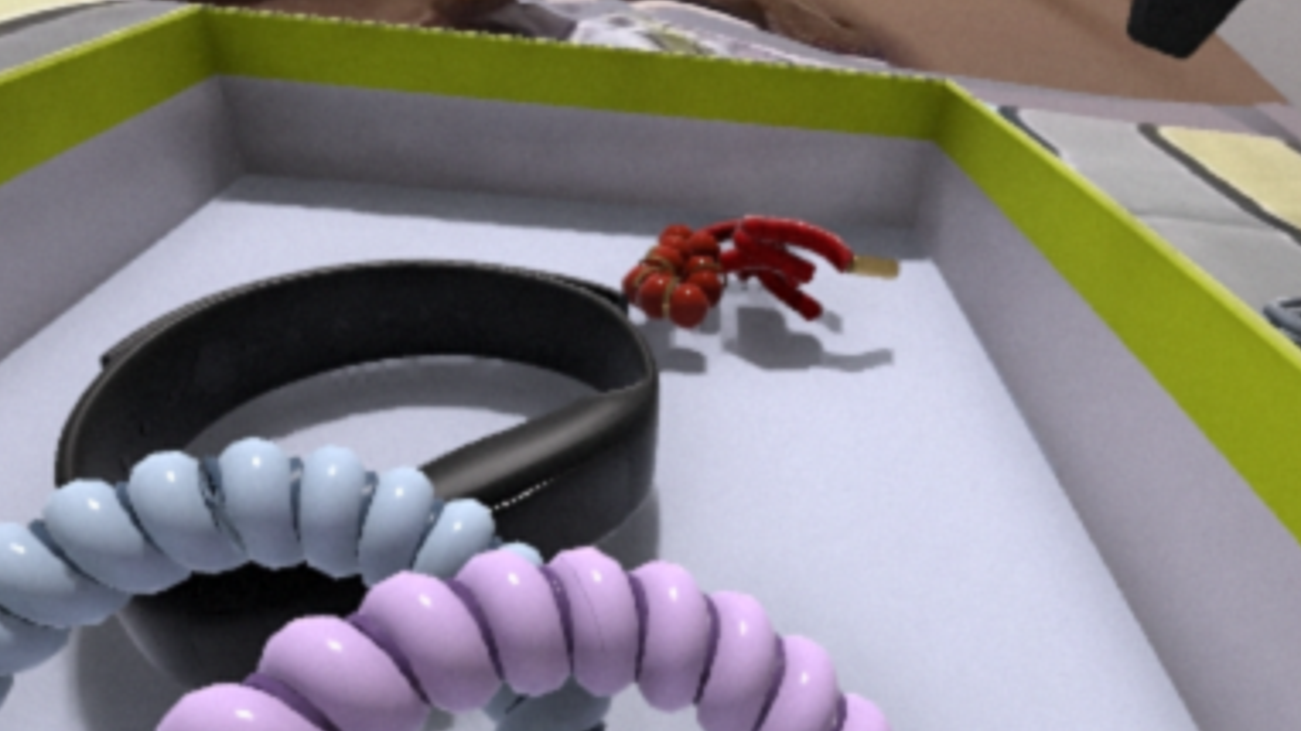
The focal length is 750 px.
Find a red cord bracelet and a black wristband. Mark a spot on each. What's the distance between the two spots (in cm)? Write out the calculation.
Red cord bracelet: pixel (763, 254), depth ~ 12.0 cm
Black wristband: pixel (121, 411), depth ~ 7.8 cm
Gap in the image plane ~ 7.3 cm
Depth gap = 12.0 - 7.8 = 4.2 cm
Straight-line distance = sqrt(gap in the image plane**2 + depth gap**2) = sqrt(7.3**2 + 4.2**2) = 8.4 cm
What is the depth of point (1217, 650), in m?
0.077
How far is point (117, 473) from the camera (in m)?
0.076
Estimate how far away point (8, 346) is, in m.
0.104
